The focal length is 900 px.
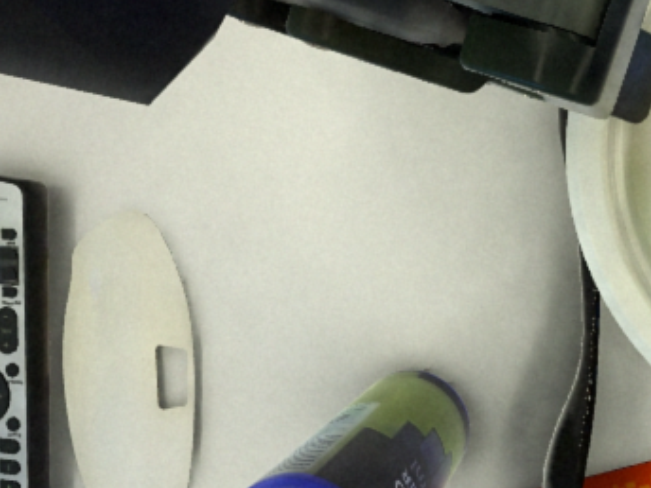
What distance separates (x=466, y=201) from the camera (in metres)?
0.378

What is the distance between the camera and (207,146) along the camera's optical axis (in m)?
0.417

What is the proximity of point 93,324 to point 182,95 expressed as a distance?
116 mm

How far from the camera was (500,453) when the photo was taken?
38.3 cm

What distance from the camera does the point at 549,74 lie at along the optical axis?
0.124 meters

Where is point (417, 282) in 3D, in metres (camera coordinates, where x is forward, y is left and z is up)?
(0.389, -0.040, -0.017)

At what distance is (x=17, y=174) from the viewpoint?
17.82 inches

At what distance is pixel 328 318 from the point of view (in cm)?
40.5

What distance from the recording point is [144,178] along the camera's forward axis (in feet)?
1.410

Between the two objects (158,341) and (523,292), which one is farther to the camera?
(158,341)

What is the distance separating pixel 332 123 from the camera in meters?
0.396

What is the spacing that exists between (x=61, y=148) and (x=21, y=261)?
0.056 m

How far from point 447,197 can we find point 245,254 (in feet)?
0.318

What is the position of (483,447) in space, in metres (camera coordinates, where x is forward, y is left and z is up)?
(0.385, -0.068, -0.088)

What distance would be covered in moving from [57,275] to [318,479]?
228mm

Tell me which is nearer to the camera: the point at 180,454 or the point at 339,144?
the point at 339,144
